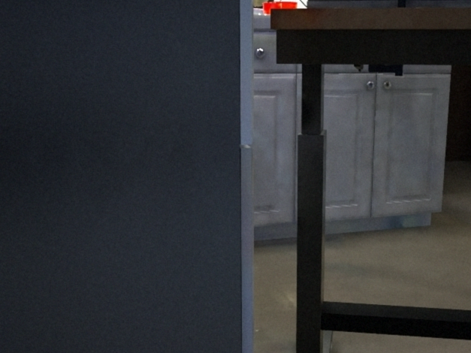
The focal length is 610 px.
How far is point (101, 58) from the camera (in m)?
0.534
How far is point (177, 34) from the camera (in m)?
0.550
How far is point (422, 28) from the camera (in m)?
0.915
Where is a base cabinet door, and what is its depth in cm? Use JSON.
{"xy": [393, 101], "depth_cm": 254.3}
